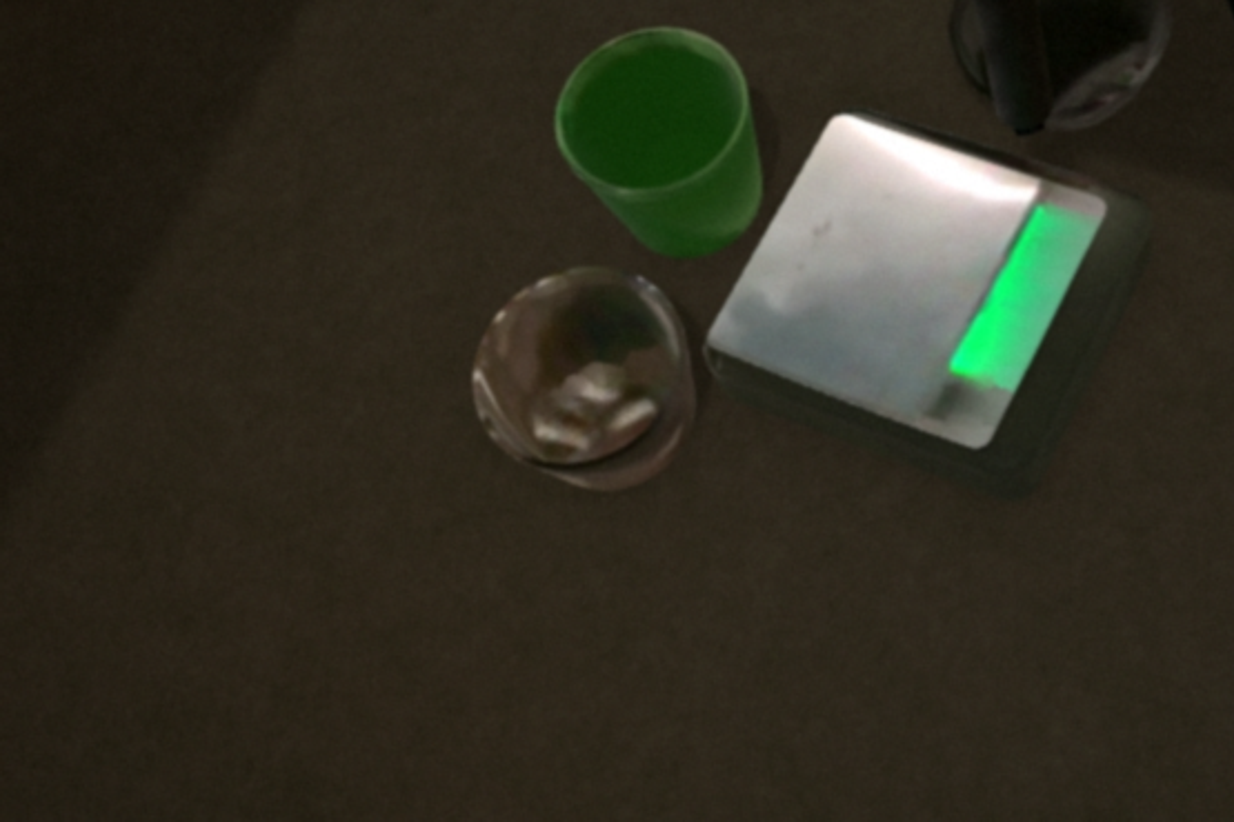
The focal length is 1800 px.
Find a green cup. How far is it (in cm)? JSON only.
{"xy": [694, 158], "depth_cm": 81.6}
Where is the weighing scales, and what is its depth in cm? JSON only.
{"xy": [997, 272], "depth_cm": 71.1}
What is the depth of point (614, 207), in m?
0.757
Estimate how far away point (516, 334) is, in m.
0.757
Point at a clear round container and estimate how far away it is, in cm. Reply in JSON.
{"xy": [590, 374], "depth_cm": 78.0}
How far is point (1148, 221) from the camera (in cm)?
72.8
